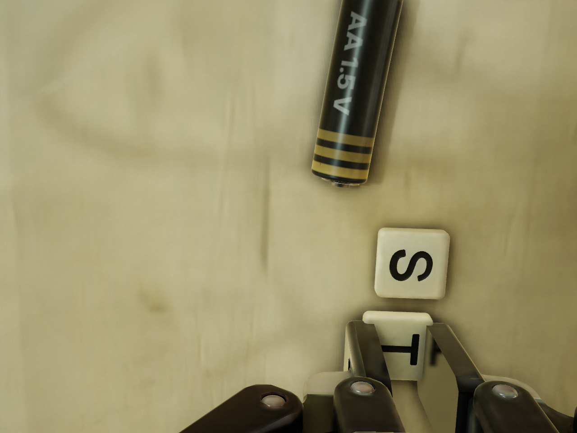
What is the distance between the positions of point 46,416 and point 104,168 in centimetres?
7.7

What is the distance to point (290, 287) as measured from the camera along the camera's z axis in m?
0.166

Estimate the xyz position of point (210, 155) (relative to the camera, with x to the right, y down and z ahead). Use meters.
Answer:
(-0.021, -0.016, 0.159)

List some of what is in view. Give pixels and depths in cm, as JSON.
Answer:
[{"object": "black battery", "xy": [355, 52], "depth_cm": 13.9}]

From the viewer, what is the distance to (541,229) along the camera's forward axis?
0.162 meters

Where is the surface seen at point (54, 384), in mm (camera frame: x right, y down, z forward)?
(-68, 49, 172)

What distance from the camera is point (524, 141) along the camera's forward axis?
15.7 cm

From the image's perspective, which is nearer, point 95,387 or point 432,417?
point 432,417

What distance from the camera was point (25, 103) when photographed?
0.156 m

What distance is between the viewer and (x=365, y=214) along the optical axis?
0.162 metres

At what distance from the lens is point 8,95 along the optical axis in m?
0.156

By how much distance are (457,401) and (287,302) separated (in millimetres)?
55

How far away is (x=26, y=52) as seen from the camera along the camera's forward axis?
15.4 centimetres

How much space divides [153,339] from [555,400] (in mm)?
118

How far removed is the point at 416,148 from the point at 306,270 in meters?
0.045

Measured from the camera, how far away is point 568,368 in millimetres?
170
